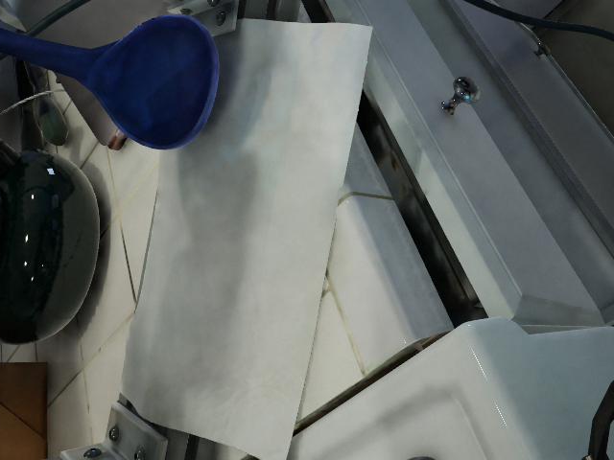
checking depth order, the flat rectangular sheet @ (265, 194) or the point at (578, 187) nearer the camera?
the flat rectangular sheet @ (265, 194)
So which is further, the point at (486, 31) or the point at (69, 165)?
the point at (486, 31)
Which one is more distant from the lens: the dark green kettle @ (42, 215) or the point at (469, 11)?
the point at (469, 11)
